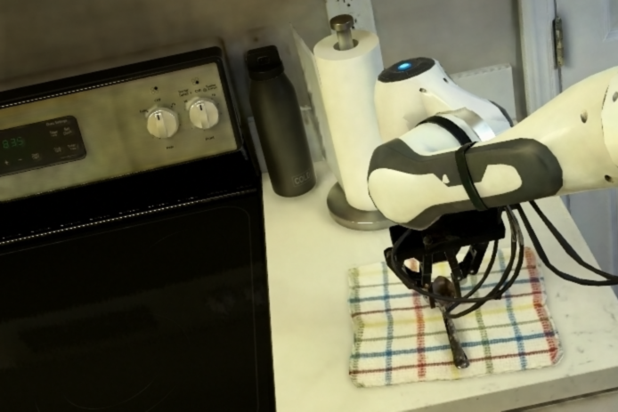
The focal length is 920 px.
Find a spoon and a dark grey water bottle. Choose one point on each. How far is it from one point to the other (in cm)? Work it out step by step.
Spoon: at (455, 342), depth ≈ 122.9 cm
Dark grey water bottle: at (282, 115), depth ≈ 153.0 cm
Gap in the image plane ≈ 40.4 cm
Depth gap = 153.0 - 122.9 = 30.1 cm
Straight-line distance = √(gap in the image plane² + depth gap²) = √(40.4² + 30.1²) = 50.4 cm
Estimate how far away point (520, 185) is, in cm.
84.2
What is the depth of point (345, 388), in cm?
121.7
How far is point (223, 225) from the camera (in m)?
1.58
